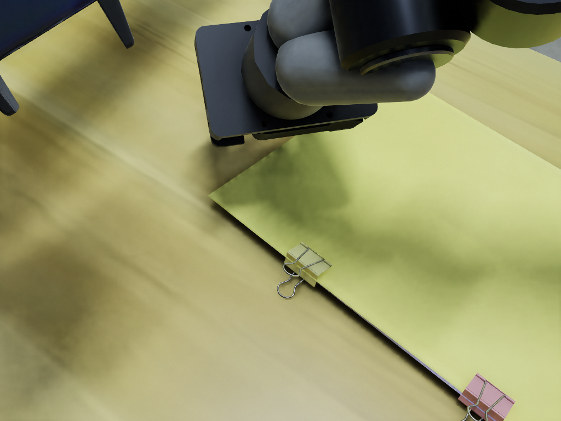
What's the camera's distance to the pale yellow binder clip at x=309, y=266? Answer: Around 39.9 centimetres.
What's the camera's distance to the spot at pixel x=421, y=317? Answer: Around 38.9 centimetres.
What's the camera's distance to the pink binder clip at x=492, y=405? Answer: Around 34.9 centimetres.
